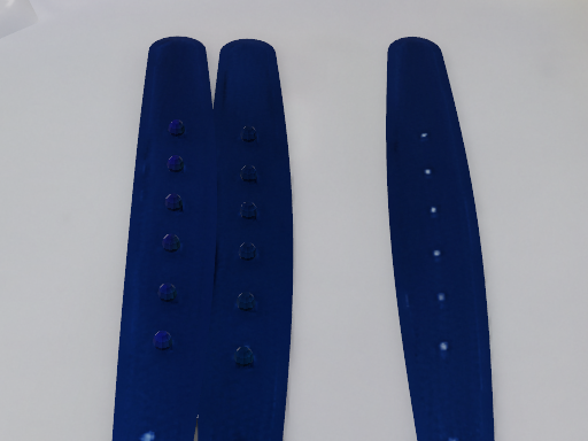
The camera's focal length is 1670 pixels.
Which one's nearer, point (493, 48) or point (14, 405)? Point (14, 405).
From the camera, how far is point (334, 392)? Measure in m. 0.768 metres.
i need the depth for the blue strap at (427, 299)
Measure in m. 0.820 metres.
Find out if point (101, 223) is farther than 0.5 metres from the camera Yes.
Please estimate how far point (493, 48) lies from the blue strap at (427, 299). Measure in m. 0.257 metres.
